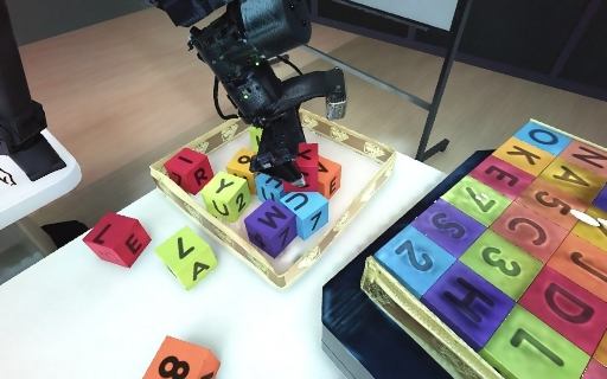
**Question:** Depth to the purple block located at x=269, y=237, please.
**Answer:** In camera coordinates, the purple block located at x=269, y=237 has a depth of 39.3 cm.

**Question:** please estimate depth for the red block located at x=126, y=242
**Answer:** The z-distance from the camera to the red block located at x=126, y=242 is 41.3 cm.

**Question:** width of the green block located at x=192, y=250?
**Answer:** The estimated width of the green block located at x=192, y=250 is 5.8 cm.

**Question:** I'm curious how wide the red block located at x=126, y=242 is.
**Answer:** To fit around the red block located at x=126, y=242, the fingers should spread 7.0 cm.

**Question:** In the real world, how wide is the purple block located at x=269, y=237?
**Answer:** The purple block located at x=269, y=237 is roughly 6.9 cm across.

